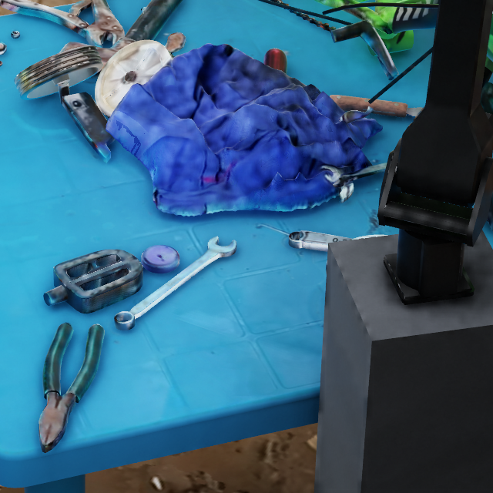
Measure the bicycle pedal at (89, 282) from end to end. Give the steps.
True size ≈ 10.5 cm
Opposite edges: (43, 297), (142, 267)
Size in pixels = √((142 − 43)² + (297 − 267)²) = 103 px
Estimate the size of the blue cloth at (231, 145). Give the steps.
True size ≈ 25.0 cm
Opposite edges: (125, 94), (336, 195)
Size in pixels = √((336 − 125)² + (195 − 94)²) = 234 px
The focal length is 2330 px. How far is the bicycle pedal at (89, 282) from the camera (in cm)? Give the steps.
Distance = focal length × true size / size in pixels = 2330 × 10.5 / 103 = 237.5 cm
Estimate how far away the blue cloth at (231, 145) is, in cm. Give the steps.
Distance = focal length × true size / size in pixels = 2330 × 25.0 / 234 = 248.9 cm
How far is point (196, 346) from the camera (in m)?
2.25
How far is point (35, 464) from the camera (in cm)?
214.5
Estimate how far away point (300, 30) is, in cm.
271.0
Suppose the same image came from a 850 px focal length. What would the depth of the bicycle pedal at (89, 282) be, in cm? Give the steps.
Distance = focal length × true size / size in pixels = 850 × 10.5 / 103 = 86.7 cm
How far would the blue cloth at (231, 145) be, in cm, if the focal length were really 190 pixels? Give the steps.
Distance = focal length × true size / size in pixels = 190 × 25.0 / 234 = 20.3 cm
